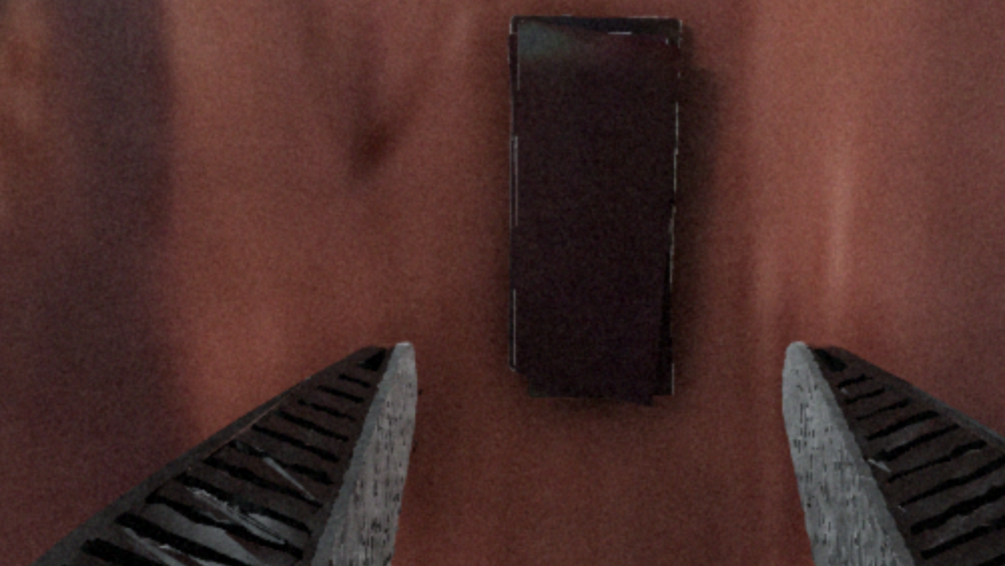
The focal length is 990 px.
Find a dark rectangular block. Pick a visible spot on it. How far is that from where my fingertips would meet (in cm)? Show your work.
Where the fingertips would meet: at (599, 351), depth ≈ 12.8 cm
Dark rectangular block: at (588, 253), depth ≈ 15.0 cm
Ahead = object depth − fingertip depth = 15.0 − 12.8 = 2.2 cm
Right of the fingertips ≈ -0.1 cm
Down from the fingertips ≈ -1.3 cm
Total distance = √(ahead² + right² + down²) = √(2.2² + (-0.1)² + (-1.3)²) = 2.6 cm
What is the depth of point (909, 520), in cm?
9.2
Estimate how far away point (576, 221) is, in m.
0.15
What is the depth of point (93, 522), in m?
0.09
